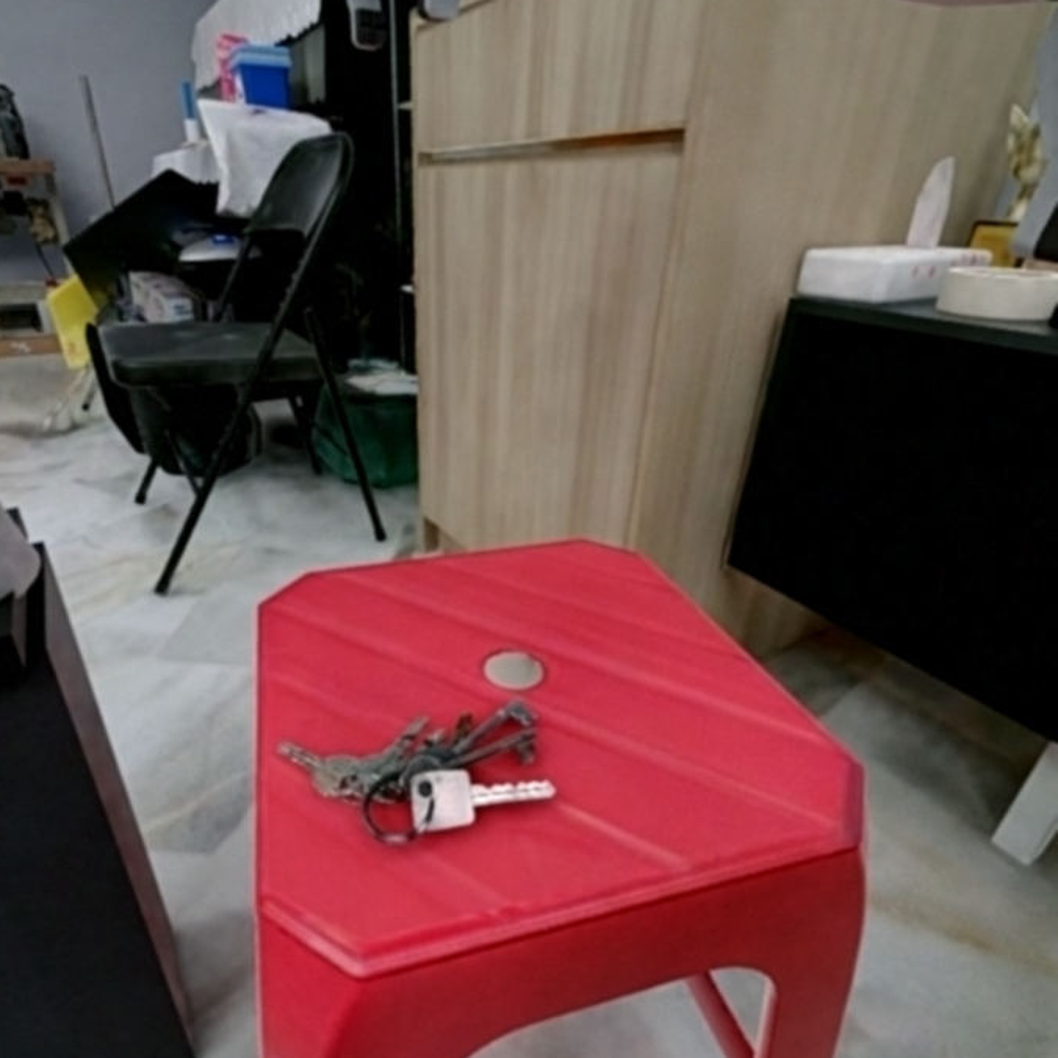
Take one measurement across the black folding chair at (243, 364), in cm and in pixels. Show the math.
Real span ≈ 36.2 cm
Edges: (111, 376), (329, 357)
Apparent span = √((329 − 111)² + (376 − 357)²) = 219 px
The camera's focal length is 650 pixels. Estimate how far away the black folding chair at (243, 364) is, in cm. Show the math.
Depth = focal length × real span / apparent span = 650 × 36.2 / 219 = 107.4 cm
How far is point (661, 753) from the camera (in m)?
0.30
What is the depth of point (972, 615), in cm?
64.3
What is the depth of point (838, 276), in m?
0.69
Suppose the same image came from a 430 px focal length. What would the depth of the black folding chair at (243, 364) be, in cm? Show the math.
Depth = focal length × real span / apparent span = 430 × 36.2 / 219 = 71.1 cm
